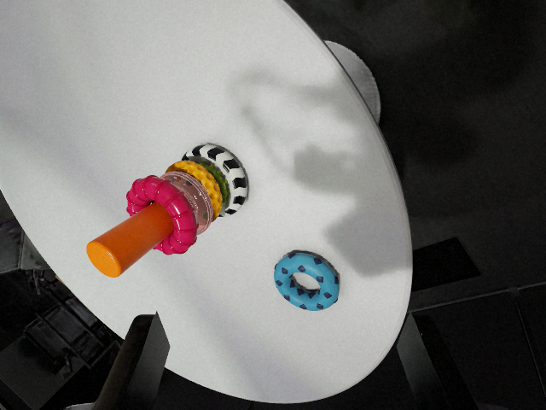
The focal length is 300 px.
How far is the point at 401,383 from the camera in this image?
4.516ft

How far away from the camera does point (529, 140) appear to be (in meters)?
1.130

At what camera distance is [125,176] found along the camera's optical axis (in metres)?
0.504

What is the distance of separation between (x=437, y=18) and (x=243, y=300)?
1.191m

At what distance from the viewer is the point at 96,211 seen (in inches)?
23.24

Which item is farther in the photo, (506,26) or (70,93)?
(506,26)

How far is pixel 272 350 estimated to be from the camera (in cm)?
56.8

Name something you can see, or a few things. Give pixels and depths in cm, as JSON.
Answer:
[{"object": "stacking toy post", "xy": [145, 237], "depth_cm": 29.1}, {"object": "pink ring", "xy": [186, 220], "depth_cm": 31.0}, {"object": "blue ring", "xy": [308, 264], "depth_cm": 39.7}]

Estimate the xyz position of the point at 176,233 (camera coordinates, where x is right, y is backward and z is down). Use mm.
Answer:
(-103, -319, 31)

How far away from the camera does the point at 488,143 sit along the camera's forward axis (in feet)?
3.895

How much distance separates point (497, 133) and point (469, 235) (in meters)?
0.474

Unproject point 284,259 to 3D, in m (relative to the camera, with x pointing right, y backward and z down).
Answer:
(0.016, -0.418, 0.076)

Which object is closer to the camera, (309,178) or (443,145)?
(309,178)

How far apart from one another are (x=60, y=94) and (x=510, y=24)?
1.329 metres

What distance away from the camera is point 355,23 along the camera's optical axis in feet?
3.884

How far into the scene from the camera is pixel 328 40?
1249 mm

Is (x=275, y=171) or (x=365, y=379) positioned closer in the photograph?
(x=275, y=171)

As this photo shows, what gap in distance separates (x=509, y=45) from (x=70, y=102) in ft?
4.353
